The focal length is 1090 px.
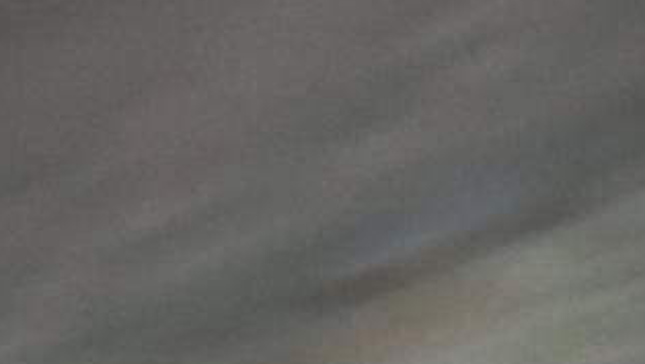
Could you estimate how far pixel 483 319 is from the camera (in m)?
0.42

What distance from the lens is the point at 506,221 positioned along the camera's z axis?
367 millimetres

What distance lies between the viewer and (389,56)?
297 millimetres

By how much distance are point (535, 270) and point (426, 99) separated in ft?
0.36

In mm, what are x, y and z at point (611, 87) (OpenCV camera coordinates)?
(84, -28, 317)

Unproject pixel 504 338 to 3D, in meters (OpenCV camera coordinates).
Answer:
(0.074, 0.063, 0.436)

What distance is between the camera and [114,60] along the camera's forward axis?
28.7 centimetres

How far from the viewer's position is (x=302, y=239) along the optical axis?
14.26 inches

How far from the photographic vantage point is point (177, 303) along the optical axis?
0.39m

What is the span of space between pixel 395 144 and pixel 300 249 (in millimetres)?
60

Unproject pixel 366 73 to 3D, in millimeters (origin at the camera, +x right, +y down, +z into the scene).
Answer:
(12, -29, 301)

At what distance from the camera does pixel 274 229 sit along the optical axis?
1.167ft

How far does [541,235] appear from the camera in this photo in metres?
0.38

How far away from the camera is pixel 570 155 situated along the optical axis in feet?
1.12
